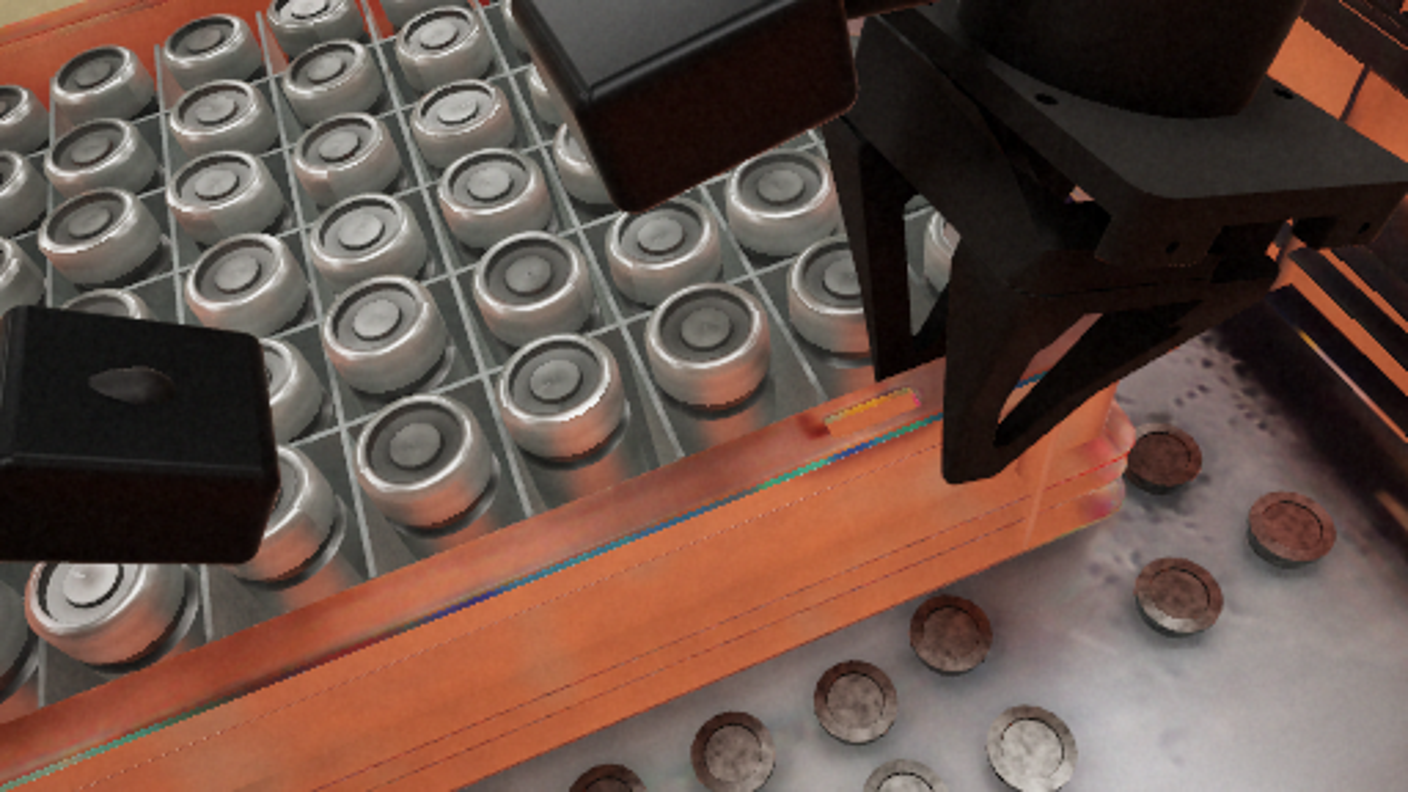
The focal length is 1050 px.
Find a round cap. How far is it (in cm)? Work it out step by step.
Position in the image: (1049, 757)
Opposite edges: (987, 748), (1077, 748)
Span in the image = 1077 − 987 = 90 px
True span ≈ 2.4 cm
Depth = focal length × true span ÷ span in the image = 1050 × 2.4 ÷ 90 = 28.0 cm
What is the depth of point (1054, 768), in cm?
28.3
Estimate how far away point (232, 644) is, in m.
0.229
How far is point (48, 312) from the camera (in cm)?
17.8
